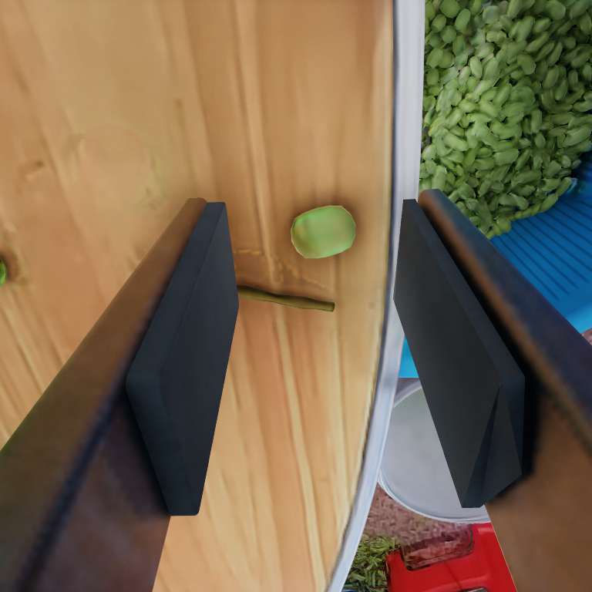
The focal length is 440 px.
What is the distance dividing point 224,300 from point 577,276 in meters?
0.34

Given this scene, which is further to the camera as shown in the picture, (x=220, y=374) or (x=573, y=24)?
(x=573, y=24)

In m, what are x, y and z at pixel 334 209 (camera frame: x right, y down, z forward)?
(0.008, -0.018, 0.089)

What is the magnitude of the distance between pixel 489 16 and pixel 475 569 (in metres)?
1.36

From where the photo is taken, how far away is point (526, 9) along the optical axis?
313 mm

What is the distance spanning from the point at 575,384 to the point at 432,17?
1.184 feet

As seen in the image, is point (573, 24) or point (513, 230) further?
point (513, 230)

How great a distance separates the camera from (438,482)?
2.630 feet

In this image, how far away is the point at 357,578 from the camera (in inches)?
53.94

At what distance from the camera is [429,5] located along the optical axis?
1.025ft

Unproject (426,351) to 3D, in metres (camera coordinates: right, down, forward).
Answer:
(0.018, 0.008, 0.061)

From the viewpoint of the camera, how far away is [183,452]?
0.04m

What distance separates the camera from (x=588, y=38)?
32.3 centimetres

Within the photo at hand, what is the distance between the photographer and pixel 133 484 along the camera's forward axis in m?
0.04

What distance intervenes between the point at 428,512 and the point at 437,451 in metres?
0.15

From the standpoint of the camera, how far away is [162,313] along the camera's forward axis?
0.05 meters
